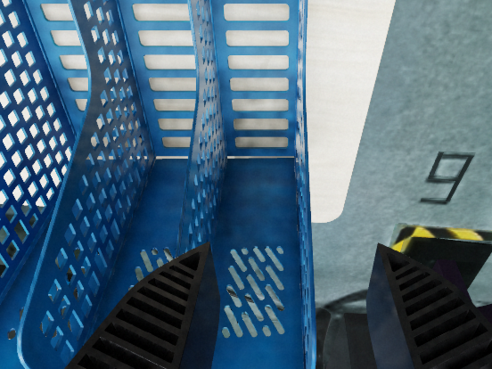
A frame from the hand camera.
From the hand's current position, pixel <256, 229> is to the left.
Distance from the claw tips to pixel <250, 206> is estimated at 32.0 centimeters.
Pixel <256, 229> lies ahead of the gripper tips, along the gripper axis, by 20.8 centimeters.
